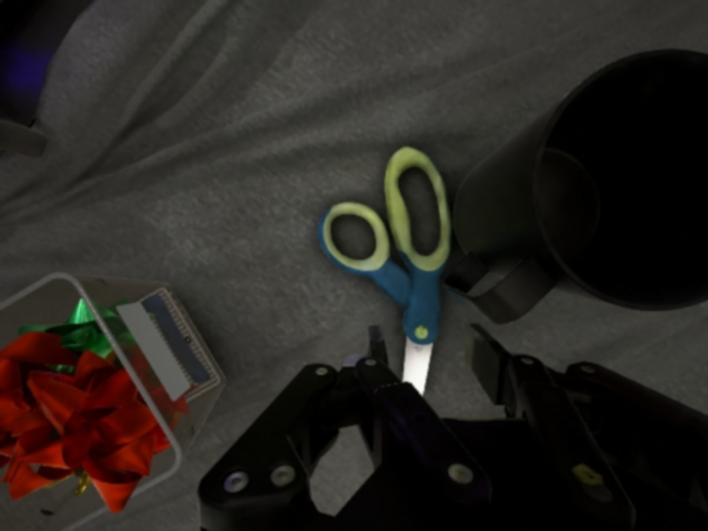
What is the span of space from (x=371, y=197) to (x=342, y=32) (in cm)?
10.6

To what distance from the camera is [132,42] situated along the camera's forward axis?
0.606 feet

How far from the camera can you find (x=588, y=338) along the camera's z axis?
0.680 ft

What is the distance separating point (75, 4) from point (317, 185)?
0.192m

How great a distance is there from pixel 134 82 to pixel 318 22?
0.389ft

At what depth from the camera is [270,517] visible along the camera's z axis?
65 millimetres

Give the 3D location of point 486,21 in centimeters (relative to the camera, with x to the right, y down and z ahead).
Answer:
(8.3, -15.4, 19.7)

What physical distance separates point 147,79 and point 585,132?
0.242m

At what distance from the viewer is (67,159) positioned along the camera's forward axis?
196 mm

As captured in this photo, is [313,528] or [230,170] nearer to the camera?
[313,528]

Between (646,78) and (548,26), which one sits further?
(548,26)

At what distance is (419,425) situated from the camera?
3.09 inches

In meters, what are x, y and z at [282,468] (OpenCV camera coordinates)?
(-0.016, 0.046, 0.070)

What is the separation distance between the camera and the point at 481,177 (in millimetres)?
149

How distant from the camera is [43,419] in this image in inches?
5.50

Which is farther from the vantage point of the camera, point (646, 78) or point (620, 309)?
point (620, 309)

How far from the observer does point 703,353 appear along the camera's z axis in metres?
0.206
